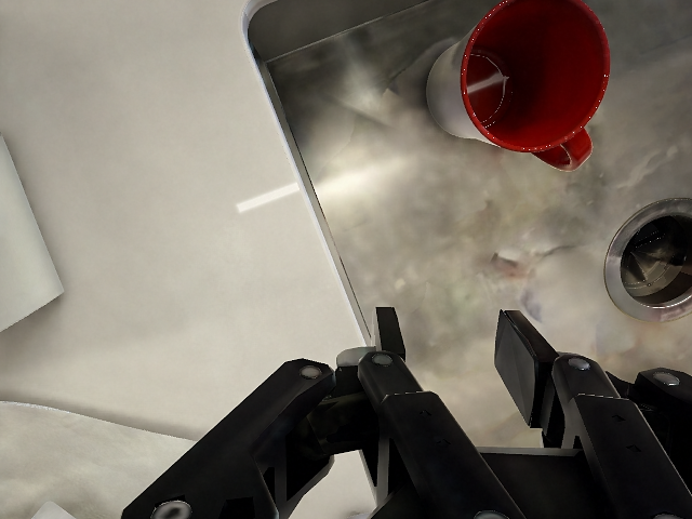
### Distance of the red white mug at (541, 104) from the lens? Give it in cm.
33.0 centimeters.

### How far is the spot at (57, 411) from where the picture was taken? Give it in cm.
23.2 centimeters.

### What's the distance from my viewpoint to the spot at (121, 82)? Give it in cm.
20.4 centimeters.

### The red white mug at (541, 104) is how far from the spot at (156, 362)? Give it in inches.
11.7 inches.

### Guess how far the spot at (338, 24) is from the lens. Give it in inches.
12.8 inches.

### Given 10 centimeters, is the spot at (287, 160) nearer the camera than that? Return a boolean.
False

